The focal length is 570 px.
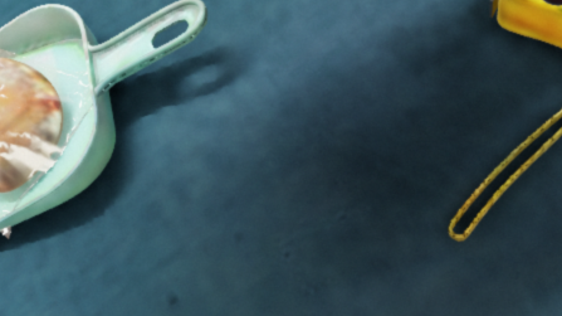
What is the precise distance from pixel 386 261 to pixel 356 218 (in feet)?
0.089

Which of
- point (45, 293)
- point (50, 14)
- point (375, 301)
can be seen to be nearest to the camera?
point (375, 301)

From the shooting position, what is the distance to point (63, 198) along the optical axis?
0.333 metres

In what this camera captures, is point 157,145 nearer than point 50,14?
Yes

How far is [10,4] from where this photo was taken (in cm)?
43.6

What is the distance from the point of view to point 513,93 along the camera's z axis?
294 millimetres

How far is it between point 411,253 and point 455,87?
0.095 metres

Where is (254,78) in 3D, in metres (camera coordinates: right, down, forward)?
(-0.015, -0.048, 0.345)

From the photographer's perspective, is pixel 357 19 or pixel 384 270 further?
pixel 357 19

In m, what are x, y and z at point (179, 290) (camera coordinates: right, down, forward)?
(-0.053, 0.069, 0.304)

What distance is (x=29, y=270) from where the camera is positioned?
0.336 m

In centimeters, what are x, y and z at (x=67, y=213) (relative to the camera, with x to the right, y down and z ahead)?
(-12.4, 3.2, 34.4)

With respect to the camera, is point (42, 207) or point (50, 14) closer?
point (42, 207)

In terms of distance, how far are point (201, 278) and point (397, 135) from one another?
0.128m

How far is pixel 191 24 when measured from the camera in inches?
12.96

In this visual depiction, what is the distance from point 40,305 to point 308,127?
176mm

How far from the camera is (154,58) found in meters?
0.332

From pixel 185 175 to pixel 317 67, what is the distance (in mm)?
99

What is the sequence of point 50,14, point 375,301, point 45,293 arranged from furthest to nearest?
1. point 50,14
2. point 45,293
3. point 375,301

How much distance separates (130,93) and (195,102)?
47 millimetres

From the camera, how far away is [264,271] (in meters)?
0.294

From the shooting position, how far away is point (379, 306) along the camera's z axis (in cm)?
27.1

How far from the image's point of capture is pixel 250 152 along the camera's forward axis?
1.067 ft
